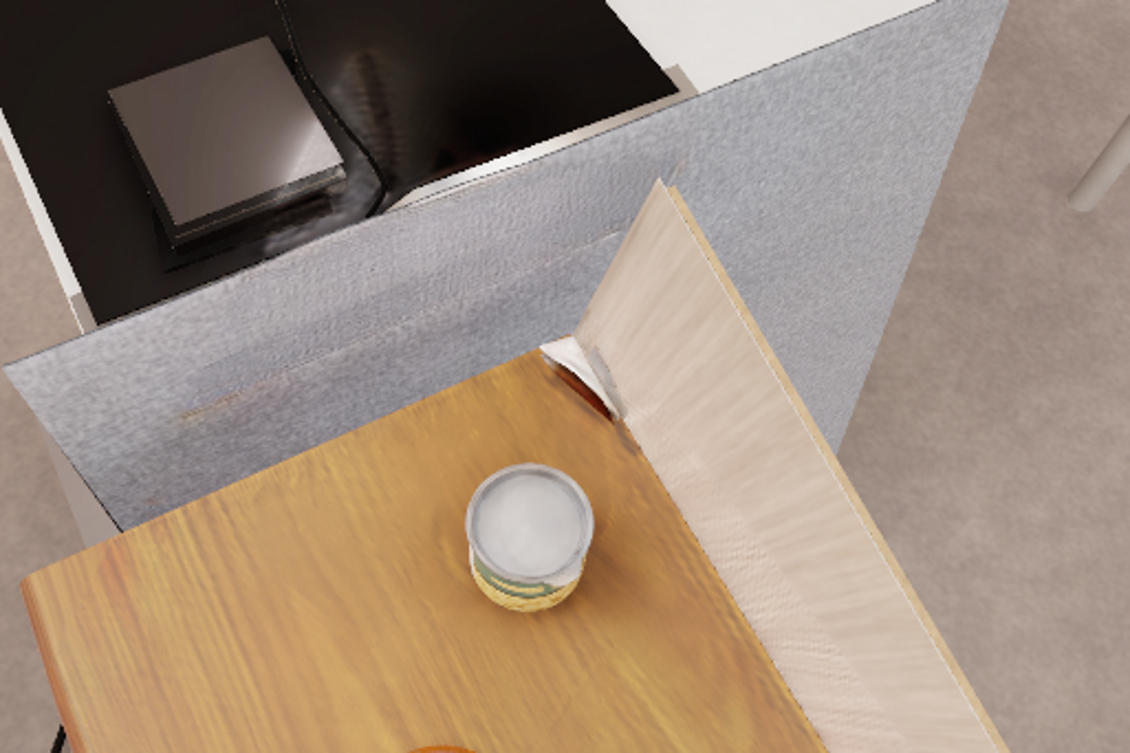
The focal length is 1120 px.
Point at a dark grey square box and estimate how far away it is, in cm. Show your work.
Position in the image: (225, 170)
Endpoints: (143, 180), (319, 119)
Size in pixels = √((319 - 143)² + (180 - 119)²) = 186 px
Actual size ≈ 11.6 cm
Distance = focal length · actual size / size in pixels = 1120 · 11.6 / 186 = 69.8 cm
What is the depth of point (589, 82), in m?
0.774
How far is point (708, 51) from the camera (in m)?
0.798
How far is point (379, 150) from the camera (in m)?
0.737
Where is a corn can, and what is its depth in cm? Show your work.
Position in the image: (490, 582)
Endpoints: (473, 574), (567, 596)
Size in pixels = √((567 - 473)² + (596 - 574)²) = 97 px
Actual size ≈ 5.3 cm
Distance = focal length · actual size / size in pixels = 1120 · 5.3 / 97 = 61.2 cm
